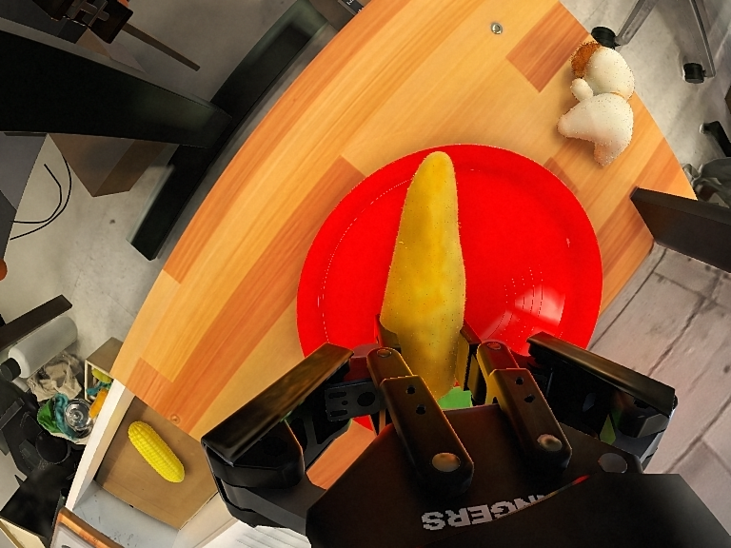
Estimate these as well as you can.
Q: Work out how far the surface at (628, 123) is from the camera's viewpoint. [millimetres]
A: 146 millimetres
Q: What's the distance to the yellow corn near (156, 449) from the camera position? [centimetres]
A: 32.1 centimetres
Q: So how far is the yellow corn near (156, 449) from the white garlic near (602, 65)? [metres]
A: 0.501 metres
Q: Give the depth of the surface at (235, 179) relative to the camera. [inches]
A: 7.3 inches
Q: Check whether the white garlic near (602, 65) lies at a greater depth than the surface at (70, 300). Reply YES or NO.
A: NO
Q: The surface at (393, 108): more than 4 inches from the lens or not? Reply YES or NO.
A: YES
